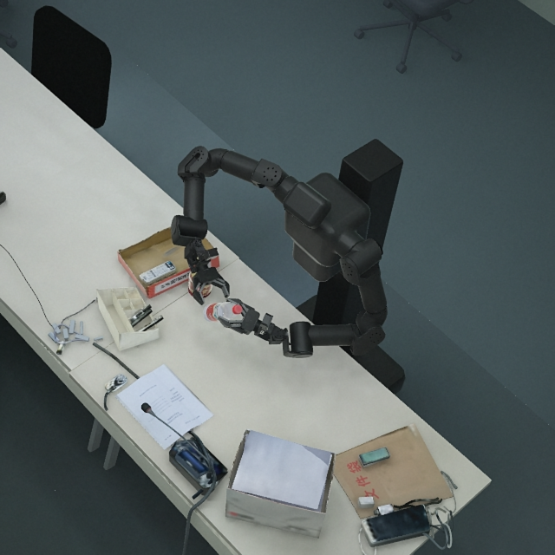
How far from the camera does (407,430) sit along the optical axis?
4228mm

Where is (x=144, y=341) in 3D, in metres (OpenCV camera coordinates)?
(-0.494, 0.236, 4.360)

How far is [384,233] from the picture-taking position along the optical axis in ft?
14.63

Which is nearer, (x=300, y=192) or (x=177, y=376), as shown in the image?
(x=300, y=192)

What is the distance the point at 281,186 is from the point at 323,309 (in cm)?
76.1

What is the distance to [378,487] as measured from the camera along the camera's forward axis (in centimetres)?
407.3

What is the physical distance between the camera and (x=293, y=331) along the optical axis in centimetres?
416.8

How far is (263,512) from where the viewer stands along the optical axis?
3.86m

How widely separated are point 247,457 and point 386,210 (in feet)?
3.54

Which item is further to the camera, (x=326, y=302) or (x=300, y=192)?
(x=326, y=302)

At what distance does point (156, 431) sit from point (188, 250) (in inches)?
25.87

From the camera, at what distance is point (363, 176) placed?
13.465 feet

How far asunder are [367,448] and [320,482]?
0.38m

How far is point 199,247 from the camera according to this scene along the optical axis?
4212 mm

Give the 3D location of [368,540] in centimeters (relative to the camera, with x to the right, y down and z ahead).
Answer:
(30.3, 88.0, 393.3)

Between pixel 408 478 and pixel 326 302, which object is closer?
pixel 408 478

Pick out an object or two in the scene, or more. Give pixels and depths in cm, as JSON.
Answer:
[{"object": "white box", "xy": [288, 477], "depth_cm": 383.9}, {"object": "clear water bottle", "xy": [211, 310], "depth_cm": 419.8}, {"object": "beige open box", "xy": [128, 301], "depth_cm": 440.7}, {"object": "flat brown rectangle", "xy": [400, 471], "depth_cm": 412.1}, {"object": "black rectangular box", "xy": [381, 535], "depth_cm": 392.5}]

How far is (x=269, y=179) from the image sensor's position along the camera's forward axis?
417.9 cm
